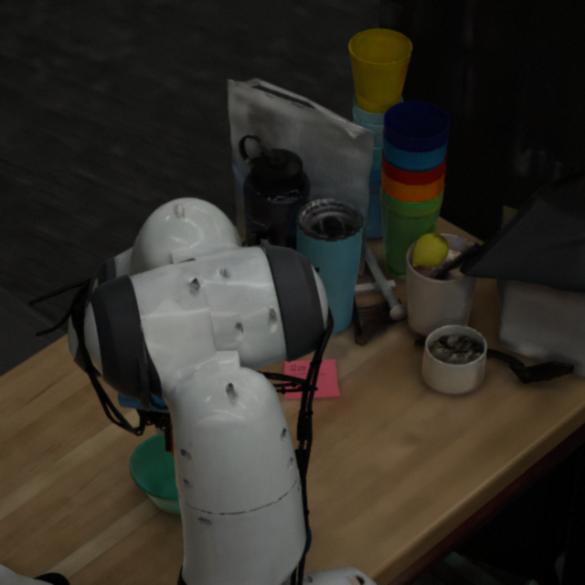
Input: Depth of the yellow cup at (377, 93) from the viewer?
Output: 2.78 meters
Input: How far into the scene is the small whitish container at (447, 381), counting from the camera?
Output: 2.69 meters
Input: From the viewpoint of this shot, is the navy cup at (423, 122) under 4.8 meters away? True or false?
Output: True
Input: Is the point at (148, 315) further away from the camera than the blue cup at (398, 161)? True or false?
Output: False
Input: How far back is the point at (523, 18) relative to the point at (254, 474), as seen by the camera?
Output: 1.28 meters
Input: Straight-line distance, the yellow cup at (377, 93) to the navy cup at (423, 122)?
Output: 0.08 meters
